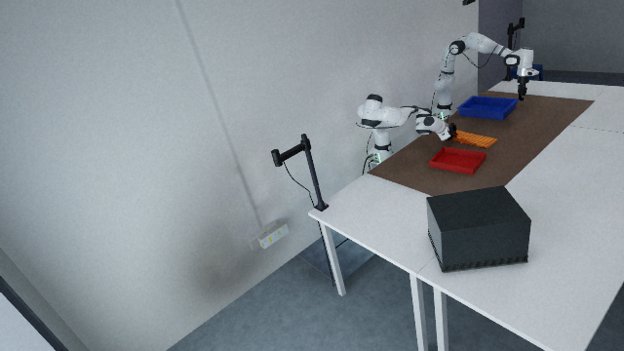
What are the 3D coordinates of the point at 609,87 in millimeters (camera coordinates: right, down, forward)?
(2311, -685, 2753)

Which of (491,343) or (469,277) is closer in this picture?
(469,277)

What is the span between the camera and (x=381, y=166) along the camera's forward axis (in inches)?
97.83

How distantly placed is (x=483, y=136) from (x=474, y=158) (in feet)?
0.985

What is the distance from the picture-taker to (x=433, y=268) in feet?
5.294

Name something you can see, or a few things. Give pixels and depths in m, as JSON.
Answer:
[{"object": "tub", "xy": [486, 108], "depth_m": 2.894}]

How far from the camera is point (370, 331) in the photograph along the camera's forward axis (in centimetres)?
224.5

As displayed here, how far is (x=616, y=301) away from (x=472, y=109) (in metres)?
1.532

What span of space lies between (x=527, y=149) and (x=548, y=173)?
29.2 centimetres

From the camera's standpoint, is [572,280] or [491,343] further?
[491,343]

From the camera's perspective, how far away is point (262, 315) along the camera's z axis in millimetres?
2545

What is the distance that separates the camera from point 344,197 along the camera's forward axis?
225.9 centimetres

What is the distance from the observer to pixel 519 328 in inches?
50.91

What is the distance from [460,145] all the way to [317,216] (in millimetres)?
1161

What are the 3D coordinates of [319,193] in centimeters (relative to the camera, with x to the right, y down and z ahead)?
(4.4, 10.9, 214.9)

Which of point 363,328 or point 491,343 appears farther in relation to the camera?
point 363,328

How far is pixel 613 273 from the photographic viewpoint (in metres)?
1.396

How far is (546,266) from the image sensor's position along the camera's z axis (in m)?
1.491
